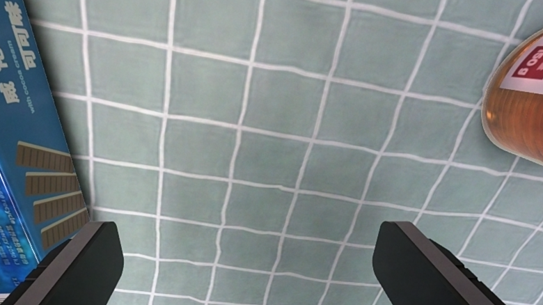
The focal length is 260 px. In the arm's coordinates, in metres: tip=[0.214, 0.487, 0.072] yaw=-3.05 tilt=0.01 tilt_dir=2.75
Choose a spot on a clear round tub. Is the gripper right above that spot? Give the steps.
Clear round tub: at (531, 108)
Spot straight below the gripper: (243, 147)
Error right in the picture: about 0.145 m
Error up in the picture: about 0.032 m
Picture right, in the arm's axes = (cos(yaw), sin(yaw)) = (cos(-3.05), sin(-3.05)) = (-0.996, -0.091)
Picture up, in the arm's axes = (-sin(yaw), cos(yaw)) = (0.091, -0.996)
Move = error right * picture right + error up * picture up = 0.145 * (-0.996, -0.091) + 0.032 * (0.091, -0.996) = (-0.142, -0.045) m
Goal = tip + move = (0.214, 0.487) + (-0.142, -0.045) = (0.072, 0.442) m
Length of the move = sqrt((-0.142)^2 + (-0.045)^2) = 0.149 m
Lined up (within 0.02 m)? 0.149 >= 0.02, so no
